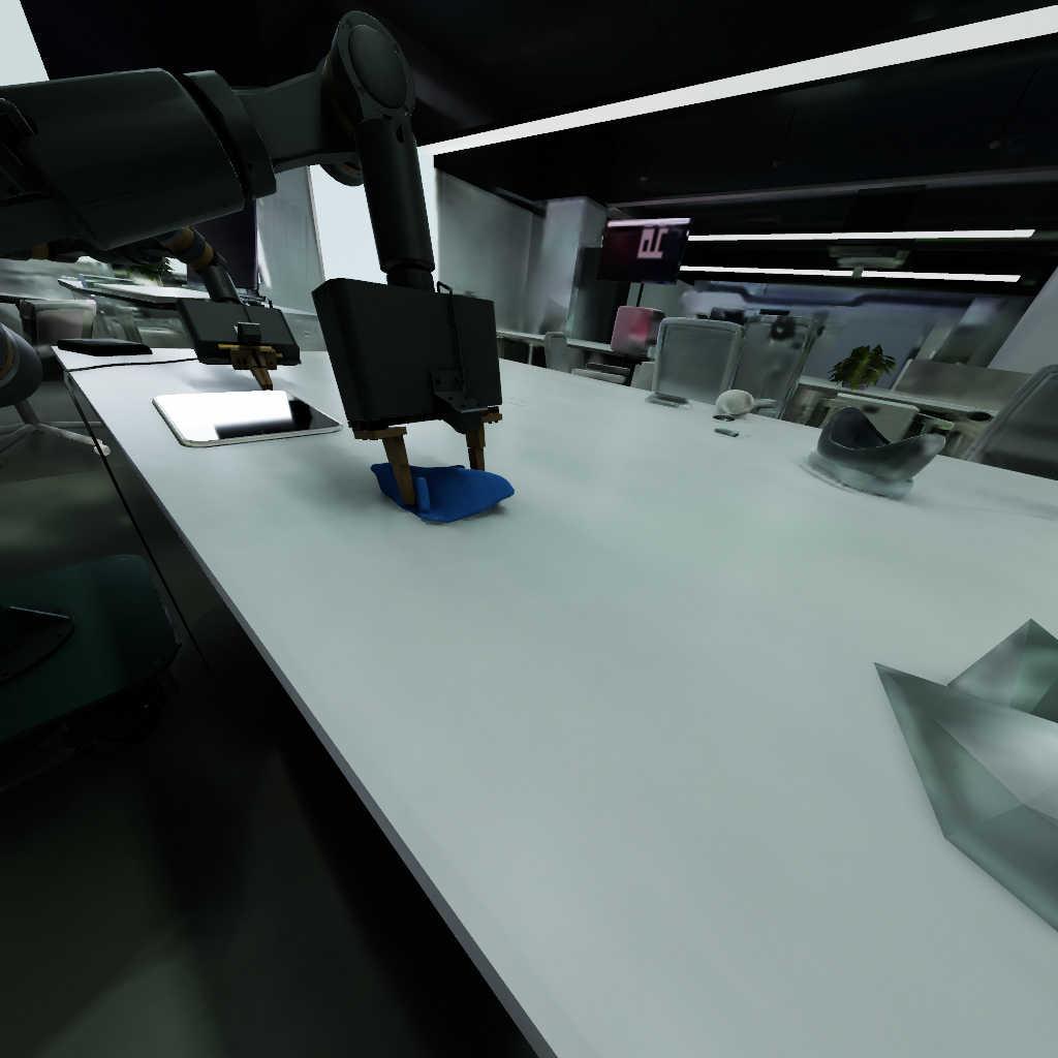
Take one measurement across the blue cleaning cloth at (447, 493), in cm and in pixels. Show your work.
Real span ≈ 12.2 cm
Opposite edges: (382, 491), (512, 495)
Apparent span = √((512 − 382)² + (495 − 491)²) = 130 px
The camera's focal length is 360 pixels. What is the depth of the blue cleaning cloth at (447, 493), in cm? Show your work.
Depth = focal length × real span / apparent span = 360 × 12.2 / 130 = 33.8 cm
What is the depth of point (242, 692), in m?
0.913
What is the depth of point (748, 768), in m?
0.159
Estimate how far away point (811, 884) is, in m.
0.126
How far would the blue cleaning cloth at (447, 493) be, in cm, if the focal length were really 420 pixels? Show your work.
Depth = focal length × real span / apparent span = 420 × 12.2 / 130 = 39.4 cm
